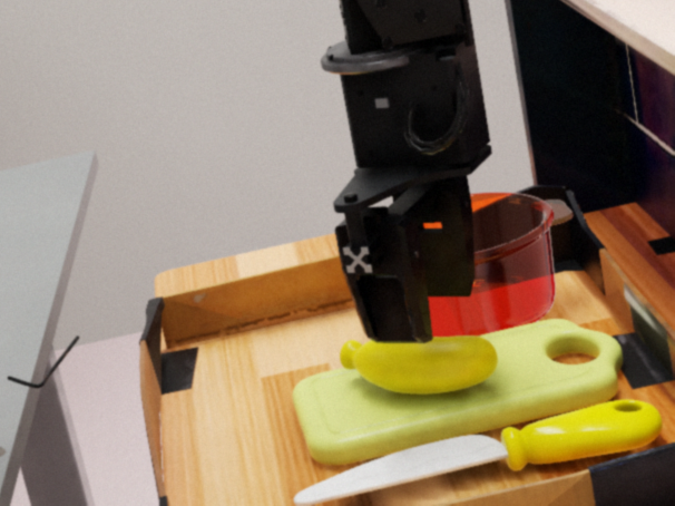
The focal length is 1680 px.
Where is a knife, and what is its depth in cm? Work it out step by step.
Pixel: (641, 430)
Edges: (328, 478), (661, 418)
Size in the image = √((661 − 328)² + (478 − 418)²) = 338 px
Physical size ≈ 12.7 cm
Distance = focal length × physical size ÷ size in the image = 1680 × 12.7 ÷ 338 = 63.1 cm
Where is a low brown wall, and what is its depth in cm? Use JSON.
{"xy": [654, 331], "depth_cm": 70.0}
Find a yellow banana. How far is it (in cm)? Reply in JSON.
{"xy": [403, 362], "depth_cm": 68.3}
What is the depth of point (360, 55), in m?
0.629
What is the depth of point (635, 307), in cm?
72.5
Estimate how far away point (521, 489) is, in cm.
57.0
